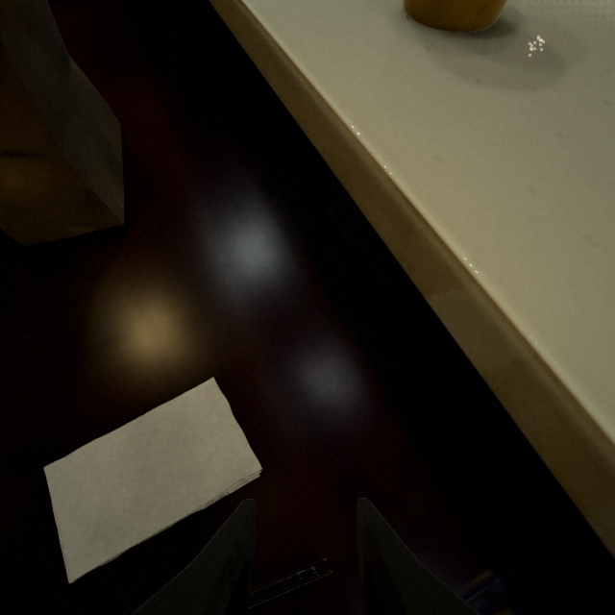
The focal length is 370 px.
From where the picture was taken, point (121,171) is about 18.7 in away.
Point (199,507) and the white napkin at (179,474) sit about 1.2 in from each other.
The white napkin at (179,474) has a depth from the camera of 11.4 in.
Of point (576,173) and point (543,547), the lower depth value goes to point (576,173).
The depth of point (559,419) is 4.2 in.
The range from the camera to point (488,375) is 5.1 in.
